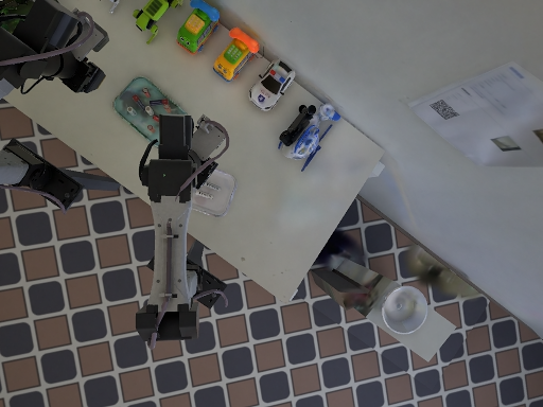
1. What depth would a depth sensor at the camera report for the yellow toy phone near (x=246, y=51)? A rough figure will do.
Approximately 99 cm
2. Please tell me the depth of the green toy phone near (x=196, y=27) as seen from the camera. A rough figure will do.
Approximately 97 cm
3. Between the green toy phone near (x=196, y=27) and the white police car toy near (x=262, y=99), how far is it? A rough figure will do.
Approximately 24 cm
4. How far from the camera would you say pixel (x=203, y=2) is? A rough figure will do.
Approximately 94 cm
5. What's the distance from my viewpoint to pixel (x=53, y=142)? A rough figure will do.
Approximately 169 cm
